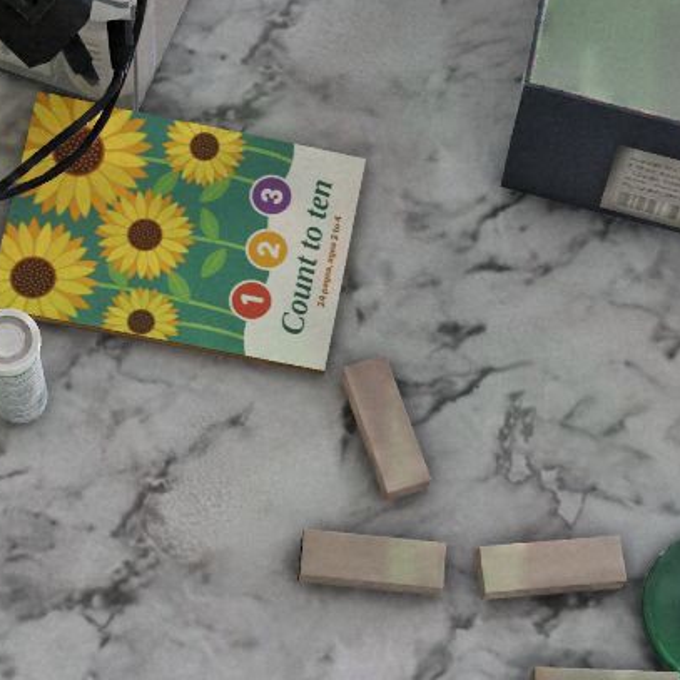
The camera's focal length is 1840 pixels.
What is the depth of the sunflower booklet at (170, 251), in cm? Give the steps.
Real span ≈ 13.0 cm
Endpoints: (153, 342), (196, 123)
Span in pixels = √((196 - 153)² + (342 - 123)²) = 223 px
Depth = focal length × real span / span in pixels = 1840 × 13.0 / 223 = 107.3 cm
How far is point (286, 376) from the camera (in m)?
1.009
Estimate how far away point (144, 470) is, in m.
0.985
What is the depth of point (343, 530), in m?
0.977
